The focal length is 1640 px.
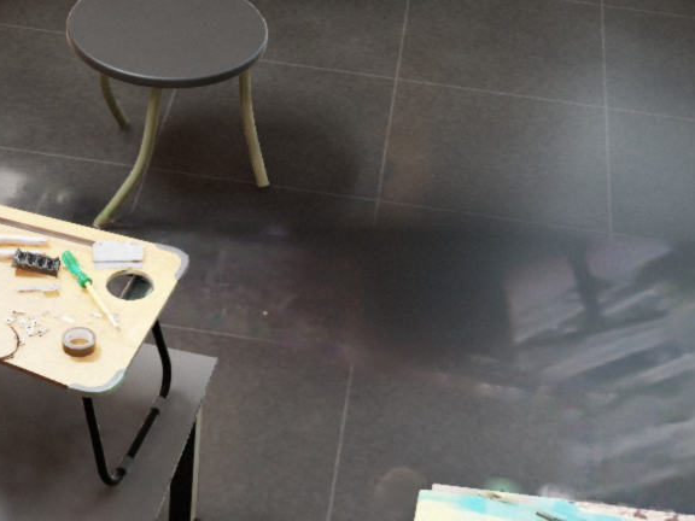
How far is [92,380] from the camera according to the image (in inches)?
101.45

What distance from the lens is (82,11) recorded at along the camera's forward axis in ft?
12.913

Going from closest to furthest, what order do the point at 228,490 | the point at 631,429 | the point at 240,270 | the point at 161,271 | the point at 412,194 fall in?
the point at 161,271
the point at 228,490
the point at 631,429
the point at 240,270
the point at 412,194

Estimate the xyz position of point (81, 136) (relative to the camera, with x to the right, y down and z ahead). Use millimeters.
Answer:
(-700, -326, 4311)

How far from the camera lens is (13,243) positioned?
282.2cm

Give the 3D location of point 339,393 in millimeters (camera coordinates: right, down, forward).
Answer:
(-17, 295, 3632)

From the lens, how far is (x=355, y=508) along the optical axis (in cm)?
336.7

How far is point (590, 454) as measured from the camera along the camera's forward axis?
3561 mm

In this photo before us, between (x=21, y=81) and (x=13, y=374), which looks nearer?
(x=13, y=374)

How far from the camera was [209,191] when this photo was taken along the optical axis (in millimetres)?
4177

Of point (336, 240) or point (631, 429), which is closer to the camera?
point (631, 429)

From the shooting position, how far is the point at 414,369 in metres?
3.719

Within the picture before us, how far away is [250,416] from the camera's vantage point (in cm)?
354.7

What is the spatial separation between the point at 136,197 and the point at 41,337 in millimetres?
1509

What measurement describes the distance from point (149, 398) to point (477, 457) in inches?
33.95

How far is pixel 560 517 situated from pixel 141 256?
1105 mm

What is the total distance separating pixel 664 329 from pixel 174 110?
145.2 centimetres

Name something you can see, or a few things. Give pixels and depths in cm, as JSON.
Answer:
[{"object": "black tape roll", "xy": [77, 333], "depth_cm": 264.2}, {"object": "grey metal cover plate", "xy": [124, 255], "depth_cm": 281.9}, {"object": "green screwdriver", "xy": [74, 262], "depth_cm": 276.5}, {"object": "black ribbed block", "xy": [38, 263], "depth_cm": 276.2}]
